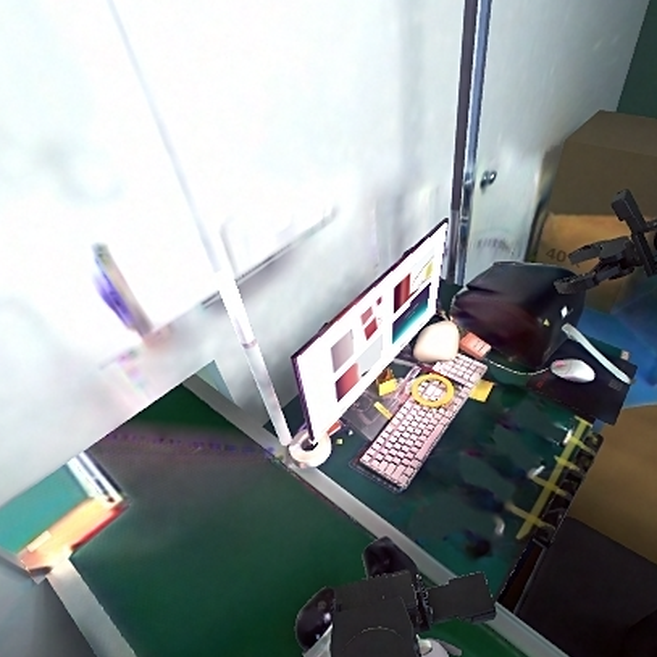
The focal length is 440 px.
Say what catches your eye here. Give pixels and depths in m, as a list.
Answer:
- white keyboard (420, 426): 1.039 m
- monitor (389, 325): 1.045 m
- black rounded case (515, 323): 1.096 m

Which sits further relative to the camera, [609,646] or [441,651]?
[609,646]

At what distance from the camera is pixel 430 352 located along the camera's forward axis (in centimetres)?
118.3

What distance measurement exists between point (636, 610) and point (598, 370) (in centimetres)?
66.4

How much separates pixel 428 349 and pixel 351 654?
896mm

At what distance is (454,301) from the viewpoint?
1.239 m

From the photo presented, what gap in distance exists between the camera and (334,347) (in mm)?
881

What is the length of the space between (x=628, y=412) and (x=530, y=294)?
3.773ft

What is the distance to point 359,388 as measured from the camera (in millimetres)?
1073

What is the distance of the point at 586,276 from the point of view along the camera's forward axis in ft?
2.719

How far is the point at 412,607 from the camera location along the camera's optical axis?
16.73 inches

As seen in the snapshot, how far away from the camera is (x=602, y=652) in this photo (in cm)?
102.7

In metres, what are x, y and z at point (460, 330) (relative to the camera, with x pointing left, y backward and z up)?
(-0.415, -1.285, -0.009)

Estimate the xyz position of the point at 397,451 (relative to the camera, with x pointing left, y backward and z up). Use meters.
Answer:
(-0.176, -1.004, -0.289)

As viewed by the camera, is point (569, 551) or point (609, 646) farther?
point (569, 551)

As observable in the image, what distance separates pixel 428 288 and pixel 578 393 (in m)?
0.472

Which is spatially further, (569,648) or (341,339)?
(569,648)

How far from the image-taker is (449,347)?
1166 mm
